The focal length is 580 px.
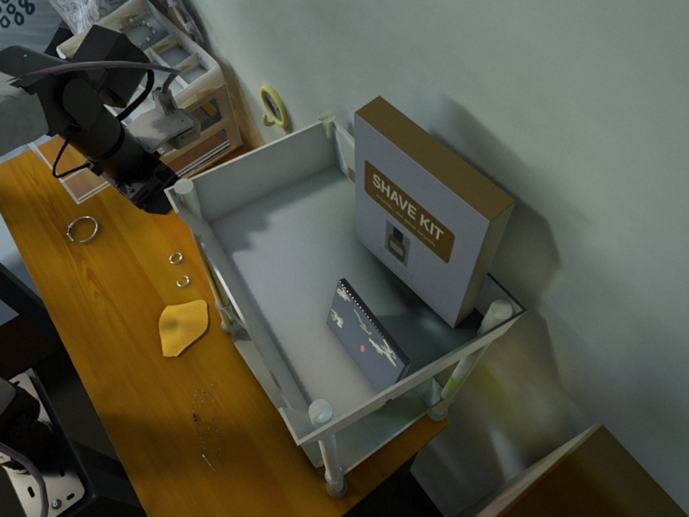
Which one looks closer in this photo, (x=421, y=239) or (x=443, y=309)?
(x=421, y=239)

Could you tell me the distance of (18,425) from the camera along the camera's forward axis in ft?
2.122

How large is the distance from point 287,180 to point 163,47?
44.7cm

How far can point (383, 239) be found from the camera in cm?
54.1

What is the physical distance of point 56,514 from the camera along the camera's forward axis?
2.318 ft

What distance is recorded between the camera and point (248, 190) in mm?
604

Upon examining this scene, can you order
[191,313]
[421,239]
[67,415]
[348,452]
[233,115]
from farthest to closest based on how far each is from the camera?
[67,415]
[233,115]
[191,313]
[348,452]
[421,239]

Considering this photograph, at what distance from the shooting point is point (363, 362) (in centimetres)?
50.7

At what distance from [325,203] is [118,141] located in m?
0.253

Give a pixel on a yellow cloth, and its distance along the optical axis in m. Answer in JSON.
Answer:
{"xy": [182, 332], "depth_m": 0.825}

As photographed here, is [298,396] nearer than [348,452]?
Yes

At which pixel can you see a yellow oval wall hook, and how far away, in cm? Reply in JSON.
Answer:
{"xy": [280, 119], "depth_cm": 79.0}

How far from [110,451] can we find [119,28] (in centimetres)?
104.6

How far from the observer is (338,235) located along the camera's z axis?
0.595 meters

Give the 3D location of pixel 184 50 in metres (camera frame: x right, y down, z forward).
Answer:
(-0.257, -0.333, 0.923)

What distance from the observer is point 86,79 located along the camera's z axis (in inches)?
22.31

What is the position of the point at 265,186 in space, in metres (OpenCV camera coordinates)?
(-0.084, -0.077, 0.612)

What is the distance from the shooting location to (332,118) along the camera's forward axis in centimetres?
59.1

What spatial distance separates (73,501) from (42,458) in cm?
7.0

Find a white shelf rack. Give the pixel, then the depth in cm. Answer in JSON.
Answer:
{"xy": [243, 213], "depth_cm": 61.3}
